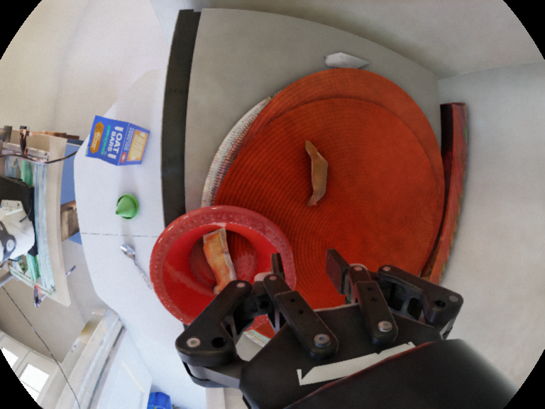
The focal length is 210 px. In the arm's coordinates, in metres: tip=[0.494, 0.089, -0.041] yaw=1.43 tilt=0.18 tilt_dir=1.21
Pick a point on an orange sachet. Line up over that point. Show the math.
Orange sachet: at (222, 263)
Spot straight below the gripper: (288, 245)
Error right in the image ≈ -0.066 m
Error up in the image ≈ -0.028 m
Image right, in the arm's axes = (cos(yaw), sin(yaw)) = (cos(1.43), sin(1.43)) = (0.140, 0.990)
Image up, in the arm's axes = (-sin(yaw), cos(yaw)) = (-0.990, 0.140)
Move = error right × image right + error up × image up = -0.066 × (0.140, 0.990) + (-0.028) × (-0.990, 0.140) = (0.018, -0.069) m
New position = tip + move = (0.494, 0.089) + (0.018, -0.069) = (0.512, 0.020) m
Distance to move = √(0.018² + (-0.069)²) = 0.071 m
Already lined up (within 0.02 m)? 0.071 ≥ 0.02, so no
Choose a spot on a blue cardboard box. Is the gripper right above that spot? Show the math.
Blue cardboard box: at (118, 139)
Spot straight below the gripper: (288, 245)
Error right in the image ≈ -0.269 m
Error up in the image ≈ 0.147 m
Image right, in the arm's axes = (cos(yaw), sin(yaw)) = (cos(1.43), sin(1.43)) = (0.140, 0.990)
Image up, in the arm's axes = (-sin(yaw), cos(yaw)) = (-0.990, 0.140)
Move = error right × image right + error up × image up = -0.269 × (0.140, 0.990) + 0.147 × (-0.990, 0.140) = (-0.183, -0.246) m
New position = tip + move = (0.494, 0.089) + (-0.183, -0.246) = (0.311, -0.157) m
Distance to move = √((-0.183)² + (-0.246)²) = 0.307 m
Lined up (within 0.02 m)? 0.307 ≥ 0.02, so no
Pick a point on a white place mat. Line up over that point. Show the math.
White place mat: at (214, 162)
Spot straight below the gripper: (288, 245)
Error right in the image ≈ -0.065 m
Error up in the image ≈ 0.081 m
Image right, in the arm's axes = (cos(yaw), sin(yaw)) = (cos(1.43), sin(1.43)) = (0.140, 0.990)
Image up, in the arm's axes = (-sin(yaw), cos(yaw)) = (-0.990, 0.140)
Move = error right × image right + error up × image up = -0.065 × (0.140, 0.990) + 0.081 × (-0.990, 0.140) = (-0.089, -0.053) m
New position = tip + move = (0.494, 0.089) + (-0.089, -0.053) = (0.405, 0.036) m
Distance to move = √((-0.089)² + (-0.053)²) = 0.104 m
Already lined up (within 0.02 m)? 0.104 ≥ 0.02, so no
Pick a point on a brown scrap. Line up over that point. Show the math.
Brown scrap: at (321, 162)
Spot straight below the gripper: (288, 245)
Error right in the image ≈ 0.046 m
Error up in the image ≈ 0.077 m
Image right, in the arm's axes = (cos(yaw), sin(yaw)) = (cos(1.43), sin(1.43)) = (0.140, 0.990)
Image up, in the arm's axes = (-sin(yaw), cos(yaw)) = (-0.990, 0.140)
Move = error right × image right + error up × image up = 0.046 × (0.140, 0.990) + 0.077 × (-0.990, 0.140) = (-0.070, 0.056) m
New position = tip + move = (0.494, 0.089) + (-0.070, 0.056) = (0.424, 0.145) m
Distance to move = √((-0.070)² + 0.056²) = 0.090 m
Already lined up (within 0.02 m)? 0.090 ≥ 0.02, so no
